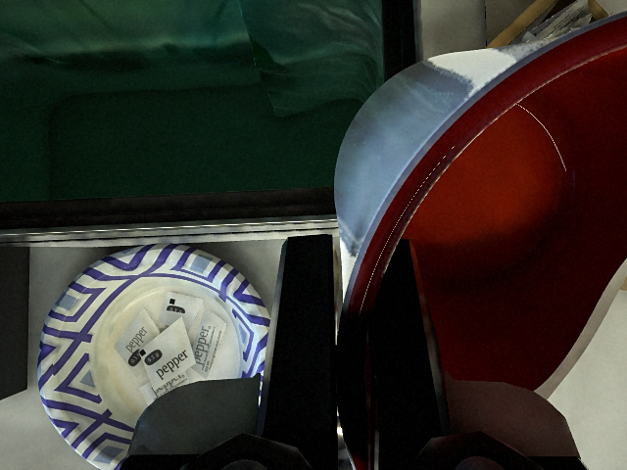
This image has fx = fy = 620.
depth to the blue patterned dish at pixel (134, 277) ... 0.409 meters
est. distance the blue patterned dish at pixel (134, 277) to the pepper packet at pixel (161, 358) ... 0.059 meters
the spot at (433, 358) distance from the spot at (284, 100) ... 0.327 meters
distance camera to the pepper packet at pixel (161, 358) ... 0.421 meters
